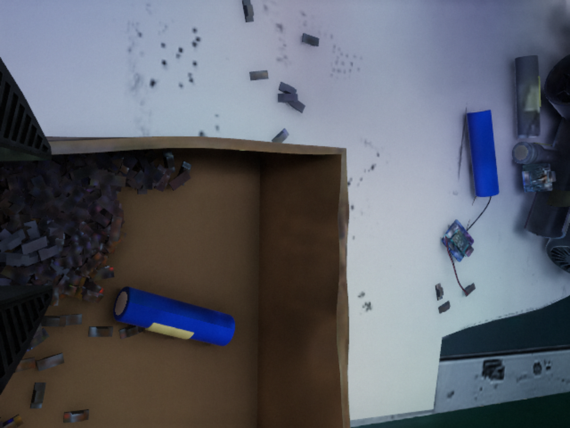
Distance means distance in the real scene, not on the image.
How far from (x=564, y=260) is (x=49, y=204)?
46.1 cm

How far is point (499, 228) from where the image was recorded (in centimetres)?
53.9

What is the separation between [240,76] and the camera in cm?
37.9

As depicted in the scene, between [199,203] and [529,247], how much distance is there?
0.342 metres

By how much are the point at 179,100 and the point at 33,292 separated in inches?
7.62

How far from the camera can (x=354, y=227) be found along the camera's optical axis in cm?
44.1

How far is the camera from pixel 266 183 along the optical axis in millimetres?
381

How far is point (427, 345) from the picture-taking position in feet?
1.619

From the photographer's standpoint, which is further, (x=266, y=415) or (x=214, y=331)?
(x=266, y=415)

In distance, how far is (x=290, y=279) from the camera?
0.364 meters

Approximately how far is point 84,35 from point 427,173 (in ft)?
0.896

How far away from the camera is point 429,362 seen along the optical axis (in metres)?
0.496

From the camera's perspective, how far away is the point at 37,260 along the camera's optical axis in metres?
0.302

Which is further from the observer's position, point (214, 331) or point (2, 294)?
point (214, 331)

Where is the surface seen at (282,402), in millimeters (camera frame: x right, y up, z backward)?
(-1, -114, -376)

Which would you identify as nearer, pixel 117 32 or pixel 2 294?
pixel 2 294

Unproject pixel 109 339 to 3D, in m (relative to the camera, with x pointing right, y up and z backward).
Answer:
(-0.095, -0.068, -0.337)
